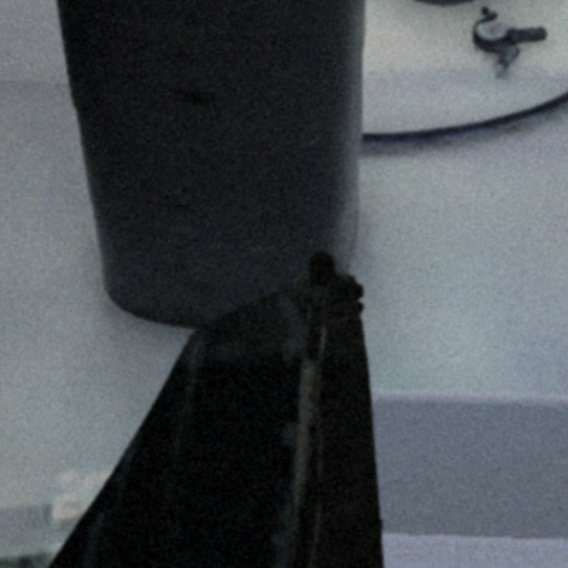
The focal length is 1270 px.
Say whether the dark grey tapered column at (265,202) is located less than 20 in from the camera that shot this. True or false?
true

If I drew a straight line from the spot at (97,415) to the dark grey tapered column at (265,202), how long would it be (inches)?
around 3 in

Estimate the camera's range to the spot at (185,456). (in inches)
around 3 in

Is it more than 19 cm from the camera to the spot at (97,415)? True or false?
true

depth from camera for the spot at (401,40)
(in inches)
around 19 in

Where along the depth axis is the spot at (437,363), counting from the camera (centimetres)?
around 39 cm

